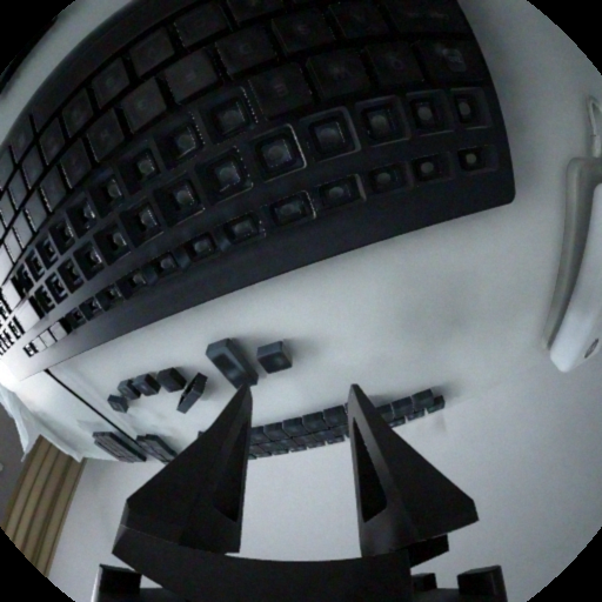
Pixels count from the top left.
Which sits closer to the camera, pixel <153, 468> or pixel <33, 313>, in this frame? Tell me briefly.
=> Pixel <33, 313>, it seems.
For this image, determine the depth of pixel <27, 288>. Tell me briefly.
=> Approximately 9.8 cm.
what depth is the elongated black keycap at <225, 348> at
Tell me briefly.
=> About 13.3 cm from the camera.
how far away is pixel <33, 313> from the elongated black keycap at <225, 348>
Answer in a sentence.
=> The distance is about 13.0 cm.
